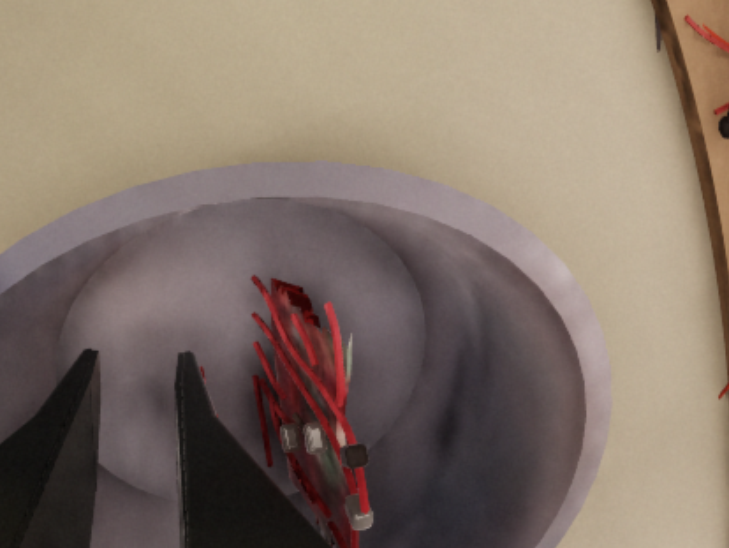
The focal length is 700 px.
**Question:** Give me the depth of the spot at pixel 506,390. Reply in plain English.
**Answer:** About 13.8 centimeters.

**Question:** How far apart, point to point, are the spot at pixel 20,203 and the spot at pixel 456,374? Reply in plain English.
**Answer:** Approximately 10.3 centimeters.

**Question:** Tell me the distance between the camera and the spot at pixel 20,203. Reply in plain English.
**Answer:** Maybe 13.5 centimeters.

**Question:** From the viewpoint of this shot, is the spot at pixel 715,23 under 8 centimeters away? Answer yes or no.
**Answer:** no

**Question:** How far away does the spot at pixel 324,414 sit from the point where this was shot? Reply in plain English.
**Answer:** Roughly 13.5 centimeters.

**Question:** how far apart the spot at pixel 324,414 and the spot at pixel 506,390
Reply in plain English.
**Answer:** ~3.7 centimeters

